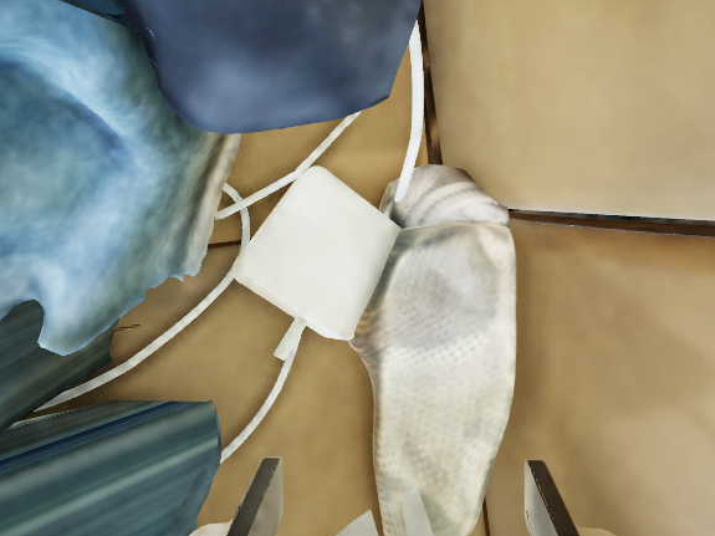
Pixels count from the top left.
which direction should the robot hand go, and how much, to face the white charging cable @ (111,376) straight on
13 centimetres left / 2 centimetres up.

Is the white charger @ (309,280) found on the right side of the jaws from the camera's view? Answer yes or no.
No.

How far forward must the end effector still travel before its fingertips draw even with the white charger @ (309,280)?
5 centimetres.

